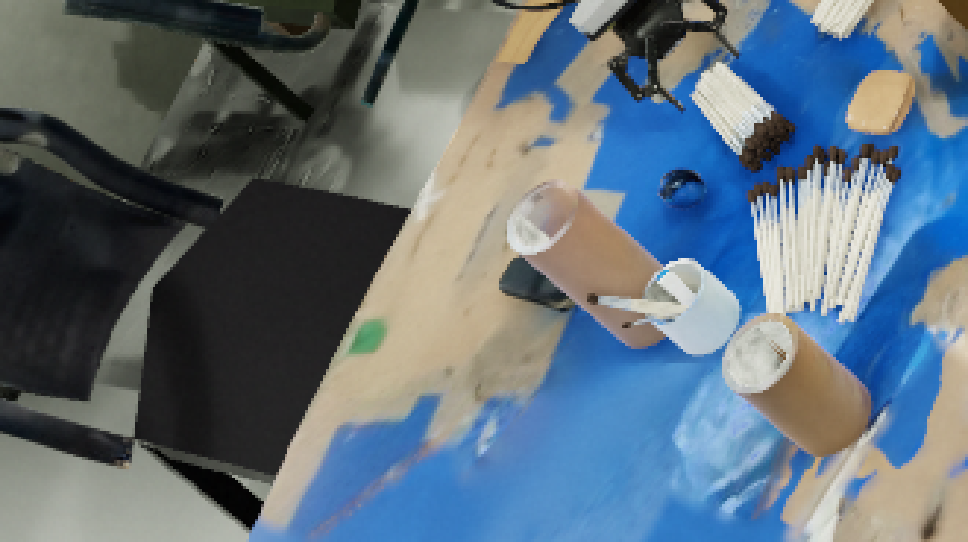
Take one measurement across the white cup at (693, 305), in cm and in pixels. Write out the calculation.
Physical size ≈ 8.1 cm
Opposite edges: (666, 333), (718, 281)
Size in pixels = sqrt((718 - 666)^2 + (333 - 281)^2) = 74 px
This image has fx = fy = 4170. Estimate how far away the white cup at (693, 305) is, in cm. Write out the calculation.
Distance from the camera = focal length * physical size / size in pixels = 4170 * 8.1 / 74 = 456.4 cm
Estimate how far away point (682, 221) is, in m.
4.811
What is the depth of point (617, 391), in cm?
471.4
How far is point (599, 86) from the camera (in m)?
5.022
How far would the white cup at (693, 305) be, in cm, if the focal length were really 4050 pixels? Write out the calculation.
Distance from the camera = focal length * physical size / size in pixels = 4050 * 8.1 / 74 = 443.3 cm
